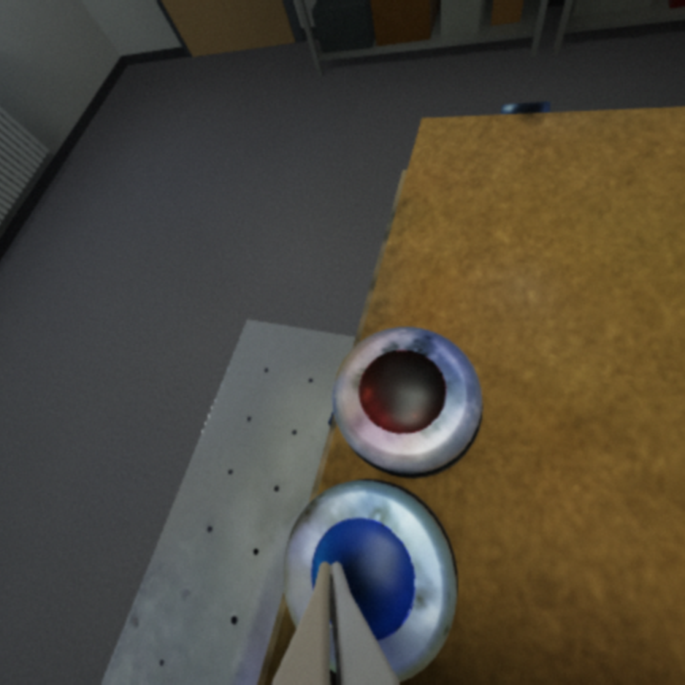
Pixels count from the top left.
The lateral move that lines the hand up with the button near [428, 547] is 0.04 m right.
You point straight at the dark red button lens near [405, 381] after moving 0.03 m right and 0.07 m up.
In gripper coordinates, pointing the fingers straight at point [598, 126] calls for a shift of 0.17 m right and 0.22 m up.
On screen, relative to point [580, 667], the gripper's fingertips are higher.
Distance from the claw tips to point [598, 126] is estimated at 0.29 m.
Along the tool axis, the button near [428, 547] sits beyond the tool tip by 0.02 m.
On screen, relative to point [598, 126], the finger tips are lower.
